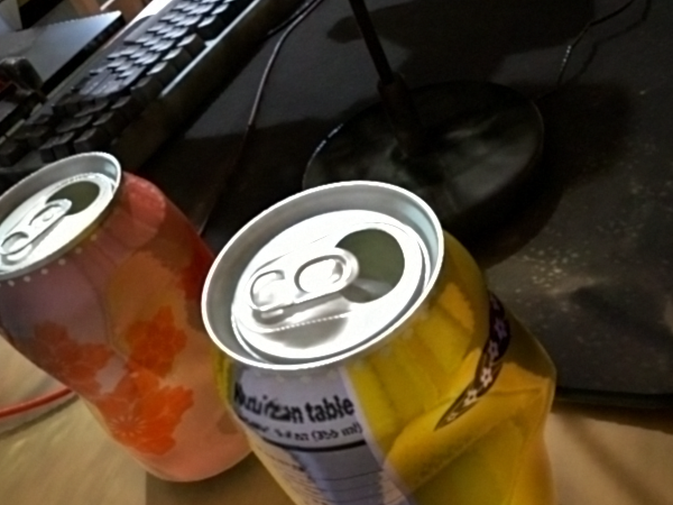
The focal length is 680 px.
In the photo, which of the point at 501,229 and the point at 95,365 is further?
the point at 501,229

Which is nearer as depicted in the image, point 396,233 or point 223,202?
point 396,233

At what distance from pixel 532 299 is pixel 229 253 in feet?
0.495

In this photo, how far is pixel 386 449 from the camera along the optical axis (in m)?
0.136

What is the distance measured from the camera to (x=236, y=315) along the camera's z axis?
0.148m

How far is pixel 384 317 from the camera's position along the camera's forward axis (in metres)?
0.134

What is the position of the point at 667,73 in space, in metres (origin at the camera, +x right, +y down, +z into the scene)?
(0.165, -0.089, 0.339)

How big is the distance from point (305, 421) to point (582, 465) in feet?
0.413

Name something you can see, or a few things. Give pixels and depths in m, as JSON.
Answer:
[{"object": "yellow can", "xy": [423, 403], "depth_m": 0.132}, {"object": "dark cable", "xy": [267, 37], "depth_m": 0.560}]

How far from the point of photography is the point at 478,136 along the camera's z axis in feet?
1.070

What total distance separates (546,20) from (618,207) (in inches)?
7.38

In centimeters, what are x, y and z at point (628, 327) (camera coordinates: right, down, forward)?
(10.4, 2.7, 24.1)

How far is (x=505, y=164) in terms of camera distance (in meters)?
0.303

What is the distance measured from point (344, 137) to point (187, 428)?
7.43 inches

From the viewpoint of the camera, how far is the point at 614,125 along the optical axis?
327 mm

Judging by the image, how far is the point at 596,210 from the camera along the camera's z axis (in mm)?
290

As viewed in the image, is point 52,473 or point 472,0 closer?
point 52,473

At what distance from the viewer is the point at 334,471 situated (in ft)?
0.462
